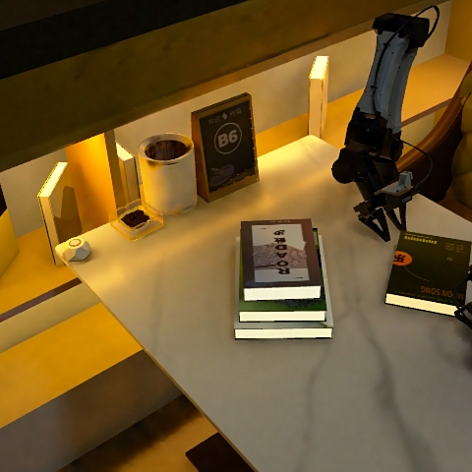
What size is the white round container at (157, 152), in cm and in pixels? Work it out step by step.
True span ≈ 19.9 cm
Opposite edges: (163, 133), (173, 215)
Apparent span = √((173 - 163)² + (215 - 133)²) = 83 px
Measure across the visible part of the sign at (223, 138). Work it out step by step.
True span ≈ 23.7 cm
Opposite edges: (220, 102), (229, 194)
Apparent span = √((229 - 220)² + (194 - 102)²) = 92 px
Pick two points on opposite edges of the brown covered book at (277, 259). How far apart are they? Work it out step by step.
True span ≈ 15.1 cm
Opposite edges: (241, 261), (317, 258)
Apparent span = √((317 - 241)² + (261 - 258)²) = 76 px
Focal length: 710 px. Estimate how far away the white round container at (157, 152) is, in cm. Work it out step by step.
Distance = focal length · true span / apparent span = 710 · 19.9 / 83 = 170.2 cm
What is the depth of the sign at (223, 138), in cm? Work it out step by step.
Distance = focal length · true span / apparent span = 710 · 23.7 / 92 = 182.9 cm
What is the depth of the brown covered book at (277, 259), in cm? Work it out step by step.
Distance = focal length · true span / apparent span = 710 · 15.1 / 76 = 141.1 cm
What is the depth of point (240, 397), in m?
1.277
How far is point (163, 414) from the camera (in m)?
2.184
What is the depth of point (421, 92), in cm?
242.6
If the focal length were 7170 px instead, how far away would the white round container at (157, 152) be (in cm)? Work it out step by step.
Distance = focal length · true span / apparent span = 7170 · 19.9 / 83 = 1719.1 cm
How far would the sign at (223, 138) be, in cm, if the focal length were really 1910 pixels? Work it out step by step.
Distance = focal length · true span / apparent span = 1910 · 23.7 / 92 = 492.0 cm
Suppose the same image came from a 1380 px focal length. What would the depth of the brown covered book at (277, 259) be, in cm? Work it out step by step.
Distance = focal length · true span / apparent span = 1380 · 15.1 / 76 = 274.2 cm
